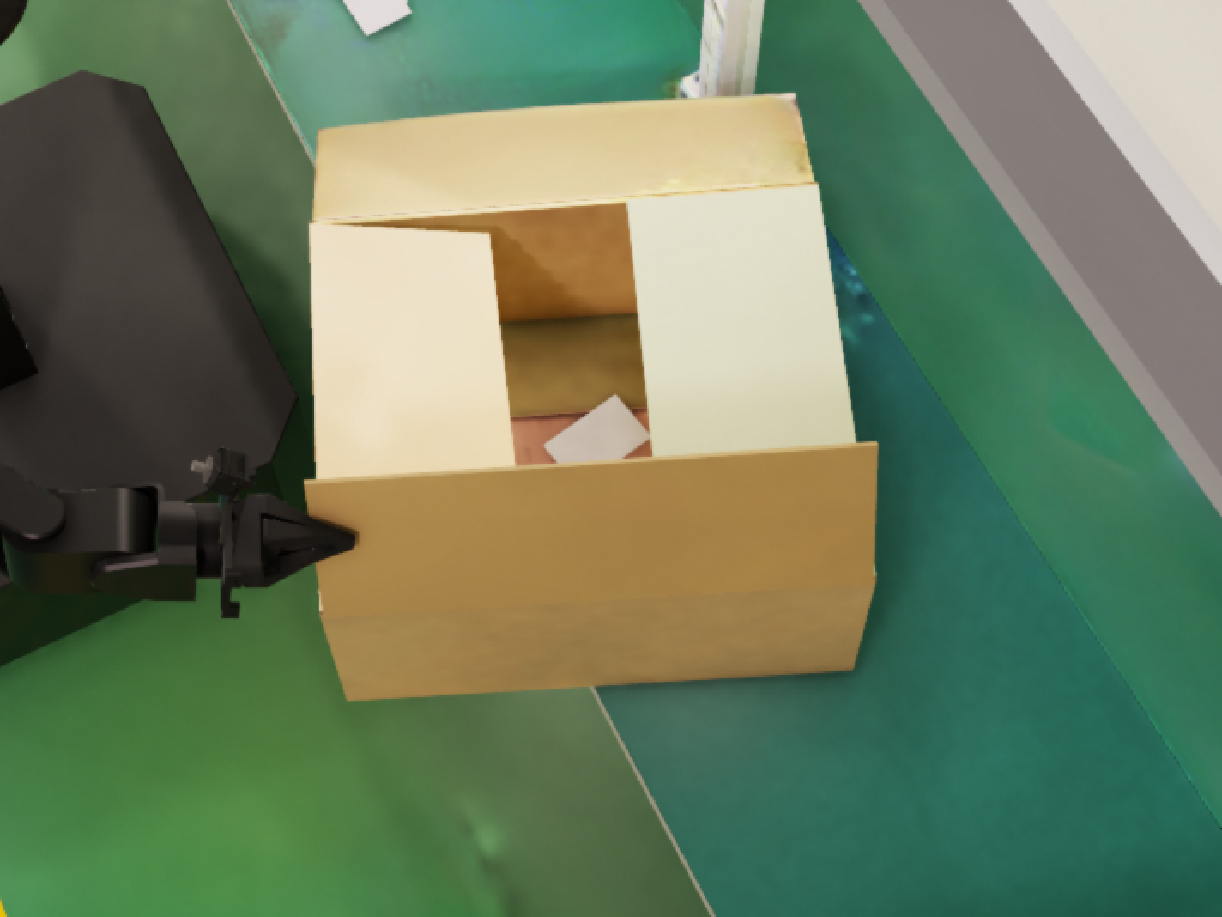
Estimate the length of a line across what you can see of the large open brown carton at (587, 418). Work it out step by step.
Physical span ~ 52.1 cm
Edges: (569, 104), (604, 685)
Span in pixels = sqrt((604 - 569)**2 + (685 - 104)**2) = 582 px
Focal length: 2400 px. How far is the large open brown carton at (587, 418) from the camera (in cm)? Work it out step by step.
Distance from the camera = focal length * physical span / span in pixels = 2400 * 52.1 / 582 = 214.8 cm
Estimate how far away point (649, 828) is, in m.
2.752
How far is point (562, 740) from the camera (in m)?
2.812
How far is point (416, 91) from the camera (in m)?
2.424
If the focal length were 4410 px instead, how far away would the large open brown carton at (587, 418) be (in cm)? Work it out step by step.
Distance from the camera = focal length * physical span / span in pixels = 4410 * 52.1 / 582 = 394.8 cm
